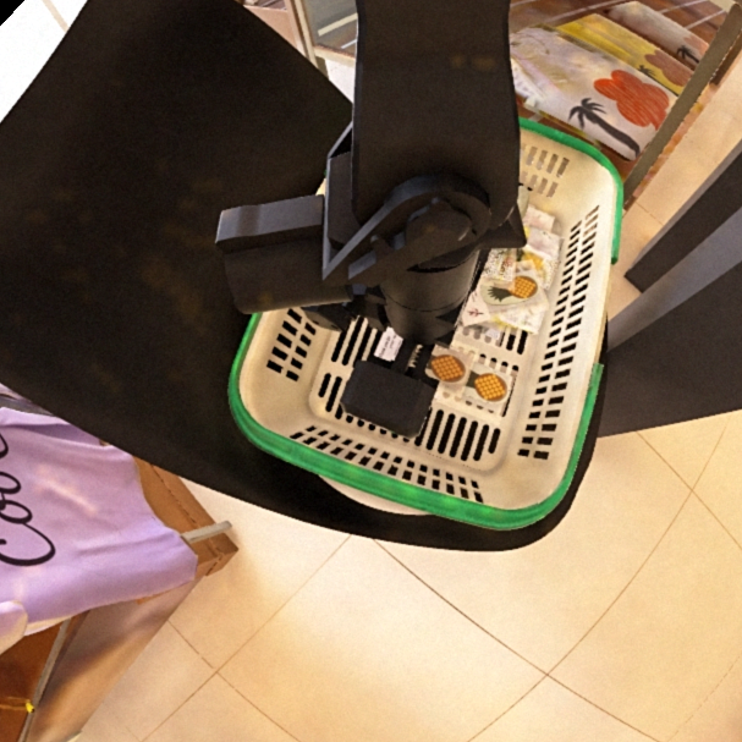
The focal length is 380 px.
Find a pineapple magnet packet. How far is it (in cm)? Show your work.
Pixel: (485, 384)
Edges: (465, 413), (487, 359)
Size in pixels = √((487 - 465)² + (413 - 359)²) = 58 px
Real size ≈ 6.4 cm
Distance = focal length · real size / size in pixels = 380 · 6.4 / 58 = 41.9 cm
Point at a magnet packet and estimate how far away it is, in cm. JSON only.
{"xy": [547, 263], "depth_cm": 42.0}
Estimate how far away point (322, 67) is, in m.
0.508
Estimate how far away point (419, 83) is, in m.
0.073
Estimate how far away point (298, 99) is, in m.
0.306
